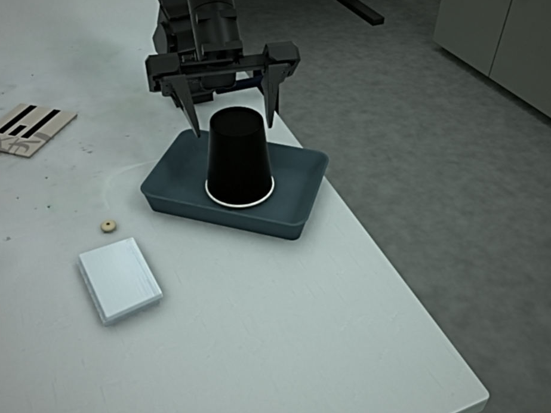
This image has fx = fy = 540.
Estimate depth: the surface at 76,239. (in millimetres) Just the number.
646
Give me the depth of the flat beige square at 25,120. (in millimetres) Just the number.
824
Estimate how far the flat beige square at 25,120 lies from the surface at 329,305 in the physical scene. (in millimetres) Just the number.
554
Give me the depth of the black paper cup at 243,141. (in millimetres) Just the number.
616
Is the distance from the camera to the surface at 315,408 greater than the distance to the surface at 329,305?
no
